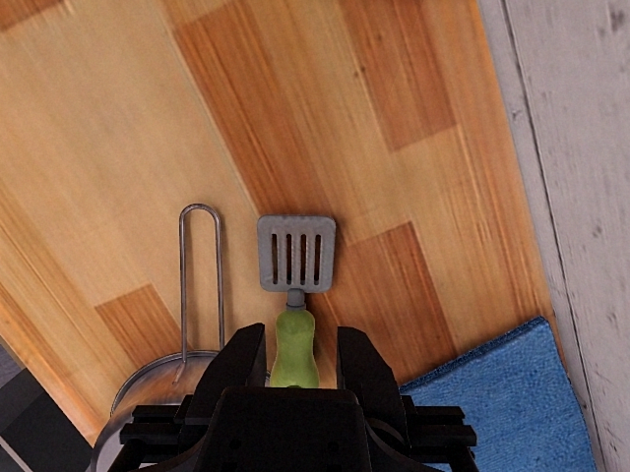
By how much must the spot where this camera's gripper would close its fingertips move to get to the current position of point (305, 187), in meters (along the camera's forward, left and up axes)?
(0.004, -0.002, 0.068)

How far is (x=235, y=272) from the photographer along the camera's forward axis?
154mm

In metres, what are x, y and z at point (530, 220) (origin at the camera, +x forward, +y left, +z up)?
(0.149, -0.097, 0.007)

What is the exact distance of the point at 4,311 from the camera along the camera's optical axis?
15.6 centimetres

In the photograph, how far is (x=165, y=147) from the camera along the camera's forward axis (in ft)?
0.449

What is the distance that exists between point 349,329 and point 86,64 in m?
0.144

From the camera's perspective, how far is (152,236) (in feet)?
0.484

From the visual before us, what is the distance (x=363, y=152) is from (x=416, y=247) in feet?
0.162

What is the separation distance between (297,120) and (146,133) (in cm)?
6.2

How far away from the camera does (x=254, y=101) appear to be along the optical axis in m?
0.132

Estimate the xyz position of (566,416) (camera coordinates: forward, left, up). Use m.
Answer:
(0.174, -0.131, -0.094)

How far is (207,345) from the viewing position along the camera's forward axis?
16.4 centimetres

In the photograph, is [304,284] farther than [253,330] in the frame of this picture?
Yes

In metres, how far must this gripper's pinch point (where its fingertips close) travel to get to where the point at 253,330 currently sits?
0.023

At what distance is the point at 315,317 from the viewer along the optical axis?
0.529 feet

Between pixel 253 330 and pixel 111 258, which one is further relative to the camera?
pixel 111 258

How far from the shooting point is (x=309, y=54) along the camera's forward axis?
12.8 centimetres

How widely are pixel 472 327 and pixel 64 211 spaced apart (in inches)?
7.70

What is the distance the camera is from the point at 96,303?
156mm

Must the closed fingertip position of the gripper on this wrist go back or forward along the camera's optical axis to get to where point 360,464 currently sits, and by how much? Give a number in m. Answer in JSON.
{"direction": "back", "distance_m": 0.086}

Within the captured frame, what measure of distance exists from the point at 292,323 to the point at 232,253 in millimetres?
41

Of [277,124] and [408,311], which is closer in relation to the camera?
[277,124]

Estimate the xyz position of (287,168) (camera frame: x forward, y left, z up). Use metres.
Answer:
(0.140, 0.011, 0.028)

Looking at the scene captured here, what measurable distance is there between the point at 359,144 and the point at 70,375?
0.181 metres

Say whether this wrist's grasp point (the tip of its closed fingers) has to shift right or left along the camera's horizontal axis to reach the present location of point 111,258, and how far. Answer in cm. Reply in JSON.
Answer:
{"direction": "left", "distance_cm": 8.6}
